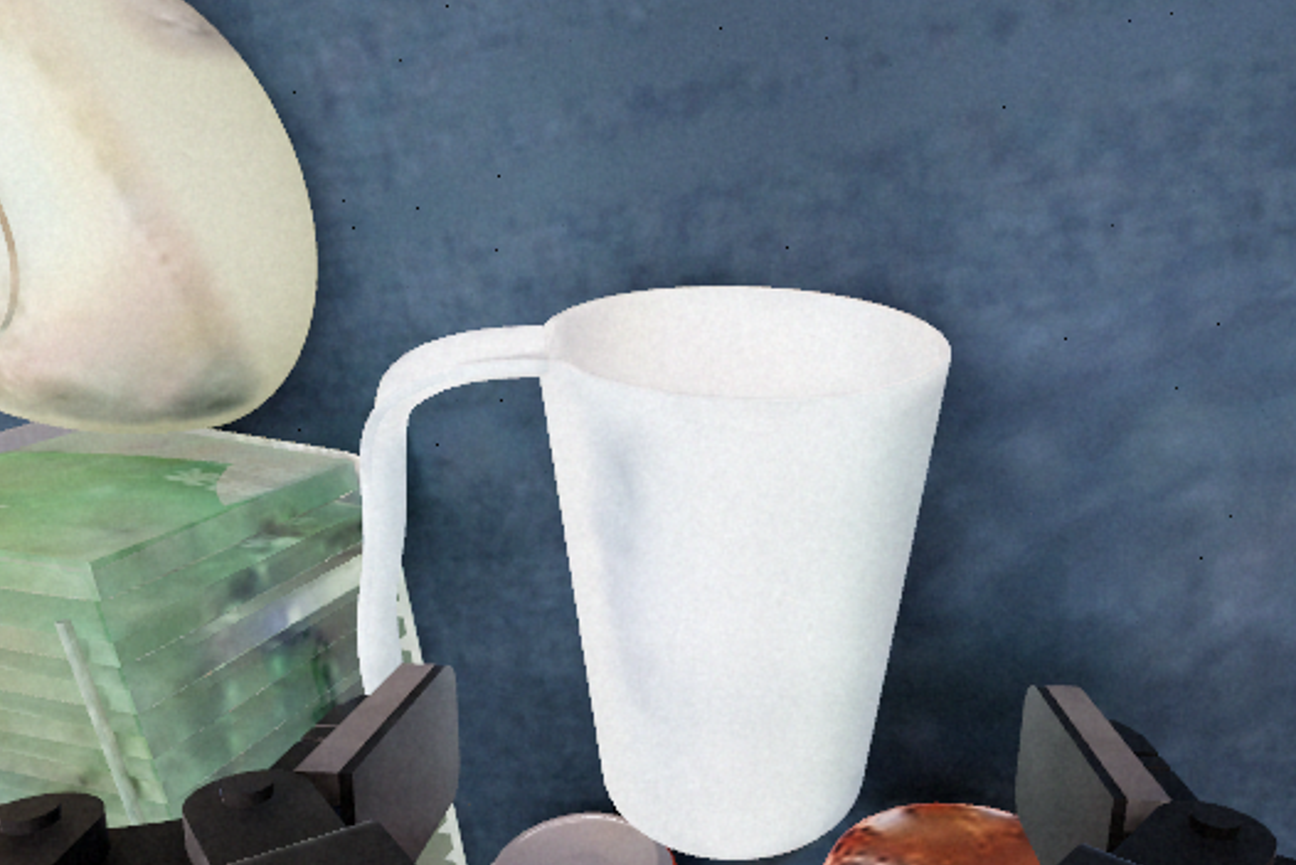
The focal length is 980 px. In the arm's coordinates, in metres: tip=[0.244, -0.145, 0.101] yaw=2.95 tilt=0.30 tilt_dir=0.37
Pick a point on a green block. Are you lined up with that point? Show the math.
Green block: at (87, 501)
Spot straight below the gripper: (786, 631)
Gap right in the image ~ -0.168 m
Gap up in the image ~ 0.000 m
Image right, in the arm's axes = (cos(yaw), sin(yaw)) = (cos(2.95), sin(2.95)) = (-0.982, 0.190)
Image up, in the arm's axes = (-sin(yaw), cos(yaw)) = (-0.190, -0.982)
Move = gap right * image right + gap up * image up = -0.168 * (-0.982, 0.190) + 0.000 * (-0.190, -0.982) = (0.165, -0.032) m
Goal = tip + move = (0.244, -0.145) + (0.165, -0.032) = (0.409, -0.177) m
Length of the move = sqrt(0.165**2 + (-0.032)**2) = 0.168 m
Lined up (within 0.02 m)? 0.168 >= 0.02, so no
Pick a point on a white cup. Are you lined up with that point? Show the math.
White cup: at (787, 491)
Spot straight below the gripper: (786, 631)
Gap right in the image ~ 0.000 m
Gap up in the image ~ 0.030 m
Image right, in the arm's axes = (cos(yaw), sin(yaw)) = (cos(2.95), sin(2.95)) = (-0.982, 0.190)
Image up, in the arm's axes = (-sin(yaw), cos(yaw)) = (-0.190, -0.982)
Move = gap right * image right + gap up * image up = 0.000 * (-0.982, 0.190) + 0.030 * (-0.190, -0.982) = (-0.006, -0.029) m
Goal = tip + move = (0.244, -0.145) + (-0.006, -0.029) = (0.238, -0.174) m
Length of the move = sqrt((-0.006)**2 + (-0.029)**2) = 0.030 m
Lined up (within 0.02 m)? 0.030 >= 0.02, so no
